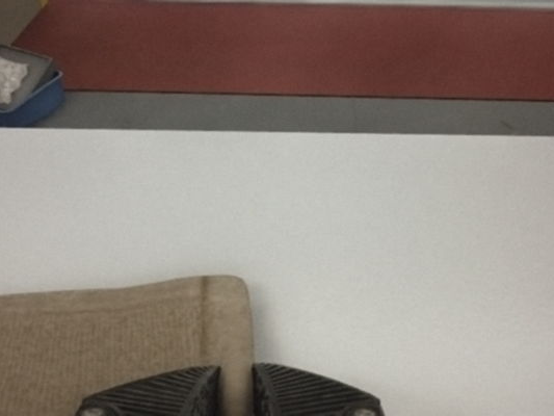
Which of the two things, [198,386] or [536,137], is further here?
[536,137]

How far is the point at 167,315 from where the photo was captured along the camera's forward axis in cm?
22.7

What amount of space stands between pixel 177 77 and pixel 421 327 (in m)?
1.969

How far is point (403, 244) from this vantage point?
0.272m

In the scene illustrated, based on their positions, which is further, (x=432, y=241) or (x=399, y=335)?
(x=432, y=241)

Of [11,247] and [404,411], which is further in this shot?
[11,247]

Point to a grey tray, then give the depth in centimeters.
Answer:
(44, 72), 187.3 centimeters

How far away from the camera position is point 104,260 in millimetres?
260

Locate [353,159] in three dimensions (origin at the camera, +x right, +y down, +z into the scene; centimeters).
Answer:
(4.0, -2.5, 32.1)

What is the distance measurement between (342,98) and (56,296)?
72.27 inches

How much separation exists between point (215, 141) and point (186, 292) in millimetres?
119

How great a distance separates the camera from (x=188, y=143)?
0.330 m

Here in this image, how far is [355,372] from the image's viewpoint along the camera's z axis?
0.720 feet

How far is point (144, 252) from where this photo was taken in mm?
264

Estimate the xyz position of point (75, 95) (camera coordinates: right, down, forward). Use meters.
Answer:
(-0.657, -0.367, 1.993)

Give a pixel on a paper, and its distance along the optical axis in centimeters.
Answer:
(12,73), 186.3 centimeters

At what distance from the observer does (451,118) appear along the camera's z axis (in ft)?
6.294

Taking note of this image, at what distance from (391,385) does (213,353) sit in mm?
63

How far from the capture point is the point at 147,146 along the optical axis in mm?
327
